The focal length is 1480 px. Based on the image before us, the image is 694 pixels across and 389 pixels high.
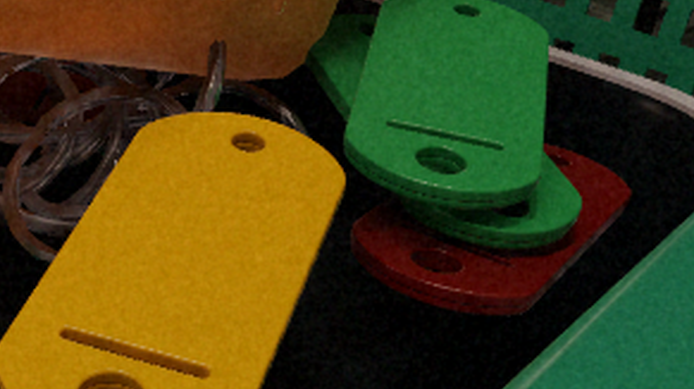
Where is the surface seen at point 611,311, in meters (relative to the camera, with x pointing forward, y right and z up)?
(0.101, 0.018, -0.008)

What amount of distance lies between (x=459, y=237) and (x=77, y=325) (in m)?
0.053

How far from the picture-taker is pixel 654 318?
101mm

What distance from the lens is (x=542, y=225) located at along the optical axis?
0.165 meters

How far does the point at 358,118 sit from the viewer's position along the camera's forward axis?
166 millimetres

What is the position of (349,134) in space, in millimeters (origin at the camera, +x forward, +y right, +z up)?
(163, 0, 6)

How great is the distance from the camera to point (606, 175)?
0.193m

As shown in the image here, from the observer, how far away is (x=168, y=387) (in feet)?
0.393

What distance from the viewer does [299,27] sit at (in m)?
0.182

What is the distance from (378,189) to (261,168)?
6.4 centimetres

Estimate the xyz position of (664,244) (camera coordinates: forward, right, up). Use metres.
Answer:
(0.114, 0.024, -0.004)

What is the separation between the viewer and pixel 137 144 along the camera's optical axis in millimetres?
147

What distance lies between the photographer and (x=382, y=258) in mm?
159

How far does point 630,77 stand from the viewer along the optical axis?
0.840 ft

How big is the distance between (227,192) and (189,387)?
0.090 ft
